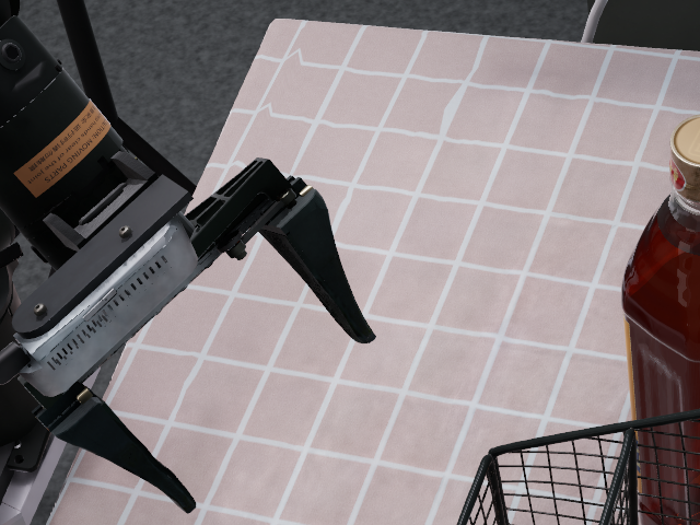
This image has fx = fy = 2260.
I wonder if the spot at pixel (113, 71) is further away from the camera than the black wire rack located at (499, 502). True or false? True.
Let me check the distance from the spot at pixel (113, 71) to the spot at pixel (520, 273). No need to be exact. 5 ft.
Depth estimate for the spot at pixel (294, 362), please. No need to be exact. 4 ft.
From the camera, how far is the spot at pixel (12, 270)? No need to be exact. 4 ft.
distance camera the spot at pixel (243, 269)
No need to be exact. 4 ft.
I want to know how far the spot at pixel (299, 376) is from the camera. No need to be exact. 4 ft.
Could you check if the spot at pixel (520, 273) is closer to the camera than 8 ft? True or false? True.
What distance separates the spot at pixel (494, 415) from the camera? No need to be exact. 4 ft.
